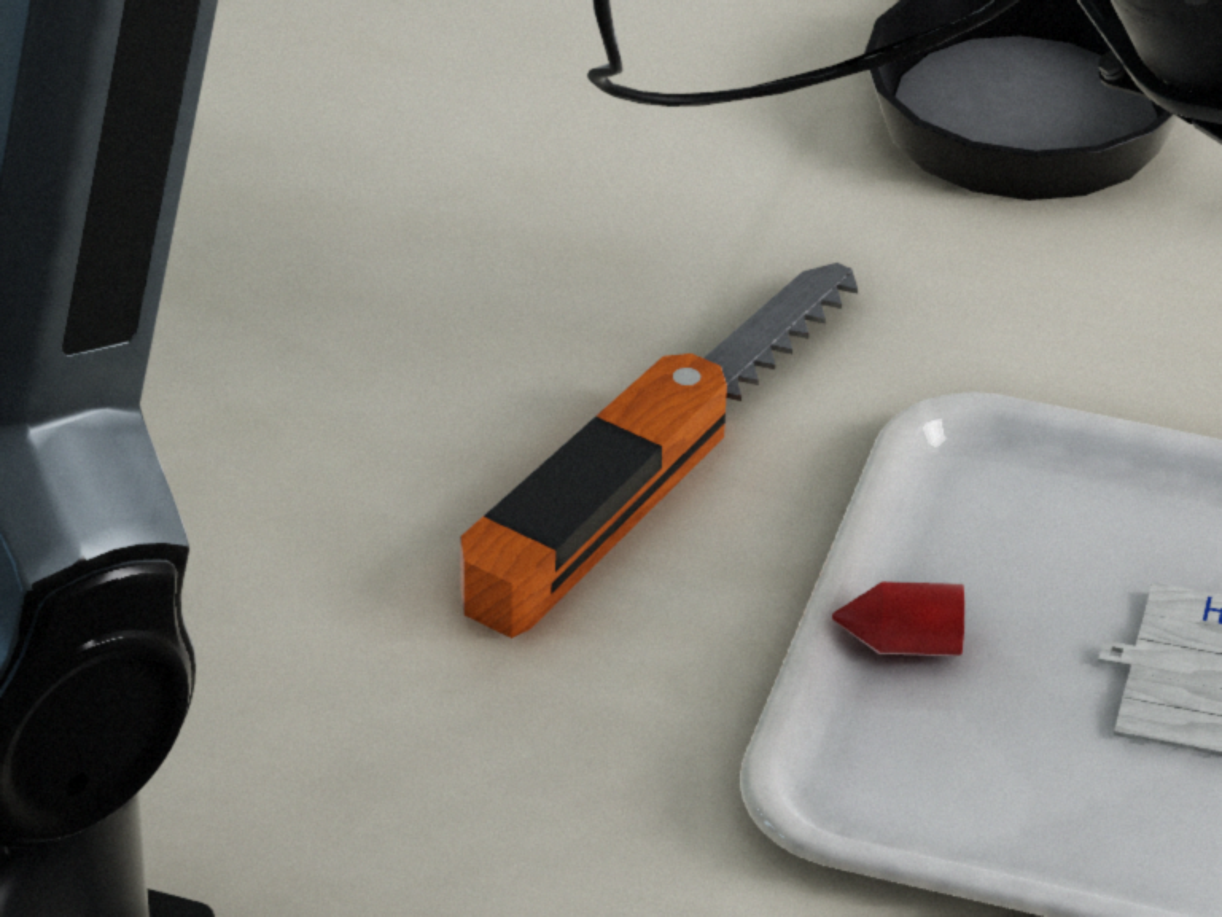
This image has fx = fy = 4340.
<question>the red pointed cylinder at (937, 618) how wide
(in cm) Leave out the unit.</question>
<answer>1.9</answer>
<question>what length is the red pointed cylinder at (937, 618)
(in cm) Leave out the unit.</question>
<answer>3.6</answer>
